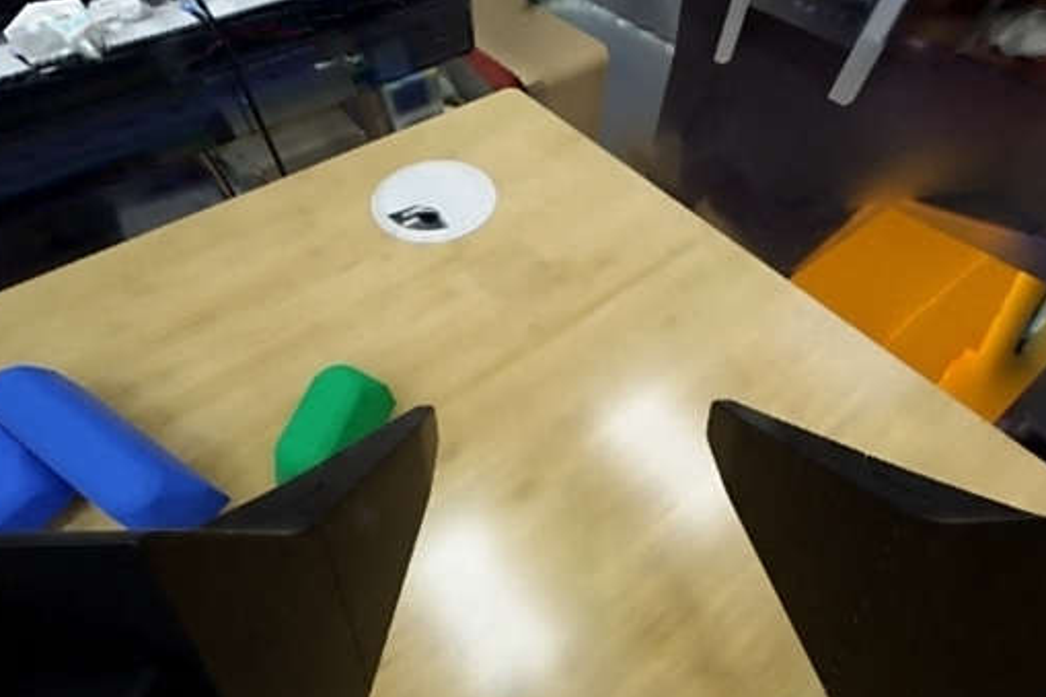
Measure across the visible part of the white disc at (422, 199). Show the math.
Actual span ≈ 9.0 cm
Edge pixels: (374, 199), (493, 199)
Span in the image = 493 - 374 = 119 px
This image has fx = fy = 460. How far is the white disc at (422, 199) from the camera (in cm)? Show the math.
Depth = focal length * actual span / span in the image = 460 * 9.0 / 119 = 34.8 cm
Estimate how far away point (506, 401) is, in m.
0.259
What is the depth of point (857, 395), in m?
0.259
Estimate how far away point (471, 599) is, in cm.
20.8
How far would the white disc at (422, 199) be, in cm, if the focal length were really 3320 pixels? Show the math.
Depth = focal length * actual span / span in the image = 3320 * 9.0 / 119 = 251.1 cm
